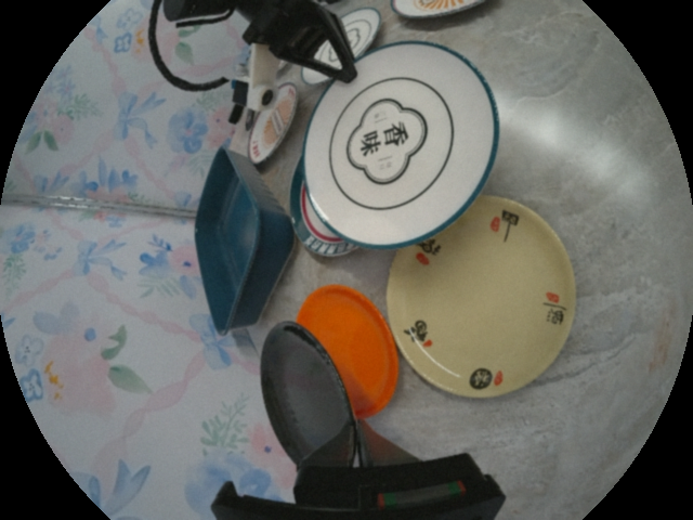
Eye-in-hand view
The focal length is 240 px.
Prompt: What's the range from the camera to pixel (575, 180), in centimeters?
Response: 11.4 centimeters

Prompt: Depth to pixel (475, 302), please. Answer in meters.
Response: 0.166 meters

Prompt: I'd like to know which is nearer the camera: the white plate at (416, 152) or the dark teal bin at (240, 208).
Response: The white plate

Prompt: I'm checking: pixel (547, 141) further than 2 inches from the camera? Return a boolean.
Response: True

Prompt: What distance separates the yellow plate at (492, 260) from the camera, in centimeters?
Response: 15.9 centimeters

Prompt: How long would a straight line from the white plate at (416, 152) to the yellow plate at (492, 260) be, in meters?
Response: 0.098 meters

